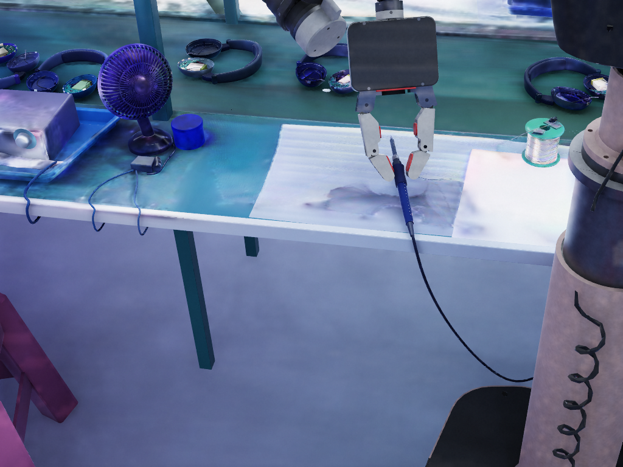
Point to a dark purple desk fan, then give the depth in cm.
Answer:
(139,70), 154.1 cm

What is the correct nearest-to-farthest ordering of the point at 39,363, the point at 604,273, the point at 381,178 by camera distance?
the point at 604,273 < the point at 381,178 < the point at 39,363

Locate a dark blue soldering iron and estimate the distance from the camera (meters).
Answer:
(399,169), 1.485 meters

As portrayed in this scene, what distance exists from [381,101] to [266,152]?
0.289 metres

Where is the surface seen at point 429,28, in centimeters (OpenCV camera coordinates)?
(19.3, -33.6, 141.8)

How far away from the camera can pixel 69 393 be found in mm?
2082

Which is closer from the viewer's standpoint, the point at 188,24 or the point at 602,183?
the point at 602,183

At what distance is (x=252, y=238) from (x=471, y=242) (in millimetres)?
1176

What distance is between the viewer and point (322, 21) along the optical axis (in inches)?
48.48

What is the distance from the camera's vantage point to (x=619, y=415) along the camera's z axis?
1317 millimetres

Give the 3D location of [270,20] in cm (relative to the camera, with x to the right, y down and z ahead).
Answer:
(-9.8, -50.8, 205.9)

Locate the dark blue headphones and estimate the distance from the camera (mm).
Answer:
(597,82), 1738 mm

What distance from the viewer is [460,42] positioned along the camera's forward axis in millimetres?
1945

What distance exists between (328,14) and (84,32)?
3.384 feet

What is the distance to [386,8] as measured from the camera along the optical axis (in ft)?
4.627

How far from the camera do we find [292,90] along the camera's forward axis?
5.950ft

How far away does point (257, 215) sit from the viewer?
1479 mm

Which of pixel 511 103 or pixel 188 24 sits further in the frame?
pixel 188 24

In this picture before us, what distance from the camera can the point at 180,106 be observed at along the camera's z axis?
1.785 meters

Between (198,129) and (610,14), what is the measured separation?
2.915 feet
